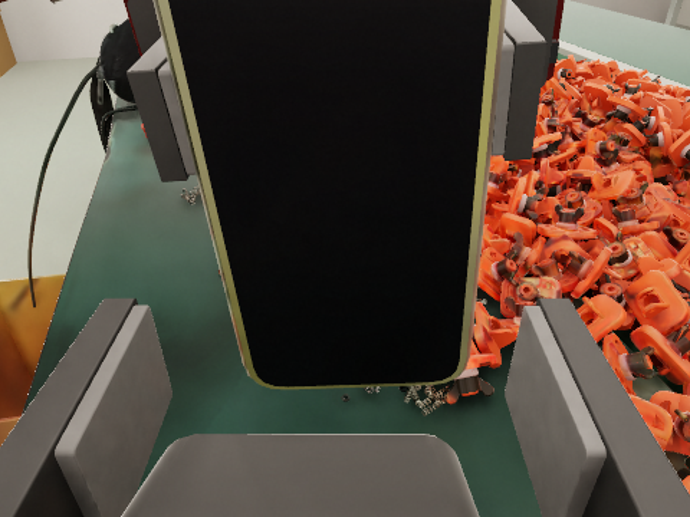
Input: Is the spot at (502, 175) beyond where the jaws end up after a 60 cm advance along their pointing direction?
A. No
B. Yes
Output: A
Input: Estimate the left/right move needed to align the gripper with the spot at (157, 66).
A. 4.1 cm to the left
B. 4.1 cm to the right
Output: A
Input: How far ahead, along the approach direction, is the spot at (157, 66) from the gripper fingers?
A. 1.3 cm
B. 3.9 cm
C. 2.2 cm
Output: B
Input: Is the tool tip left of the spot at (502, 175)?
A. No
B. Yes
Output: B
Input: Does the end effector need a leftward or rightward shift to align with the spot at (552, 211)?
A. right
B. left
Output: A
Input: How far does the hand have to reach forward to get level with the spot at (552, 211)?
A. 46.7 cm
B. 26.4 cm
Output: B
